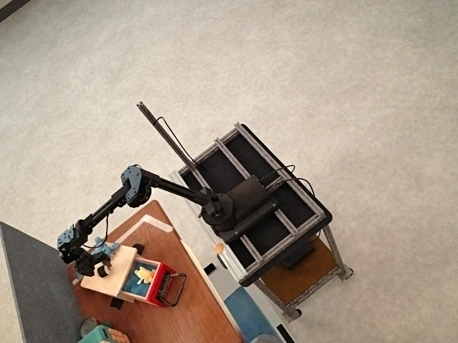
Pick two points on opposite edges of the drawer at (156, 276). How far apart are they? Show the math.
Physical size ≈ 12.3 cm
Edges: (147, 302), (162, 263)
Size in the image = √((162 - 147)² + (302 - 263)²) = 42 px
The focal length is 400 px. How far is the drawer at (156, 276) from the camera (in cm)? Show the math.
Depth = focal length × physical size / size in the image = 400 × 12.3 / 42 = 117.1 cm
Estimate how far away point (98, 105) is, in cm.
291.2
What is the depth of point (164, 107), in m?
2.65
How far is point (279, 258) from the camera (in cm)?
116.6
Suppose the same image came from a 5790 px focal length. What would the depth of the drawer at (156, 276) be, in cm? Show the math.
Depth = focal length × physical size / size in the image = 5790 × 12.3 / 42 = 1695.6 cm
